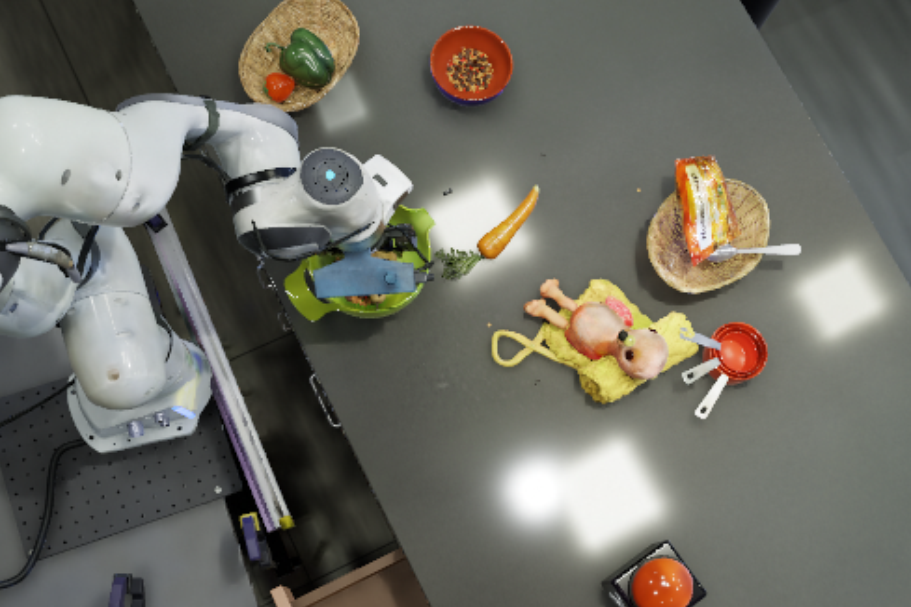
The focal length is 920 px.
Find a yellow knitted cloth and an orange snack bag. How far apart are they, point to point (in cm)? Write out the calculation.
Yellow knitted cloth: at (611, 378), depth ≈ 139.1 cm
Orange snack bag: at (703, 239), depth ≈ 145.4 cm
Offset across the image ≈ 27.2 cm
Depth offset = 145.4 - 139.1 = 6.3 cm
Distance = √(offset across the image² + depth offset²) = √(27.2² + 6.3²) = 27.9 cm
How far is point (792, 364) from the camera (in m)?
1.500
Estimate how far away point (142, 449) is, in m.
1.533
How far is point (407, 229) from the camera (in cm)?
124.2
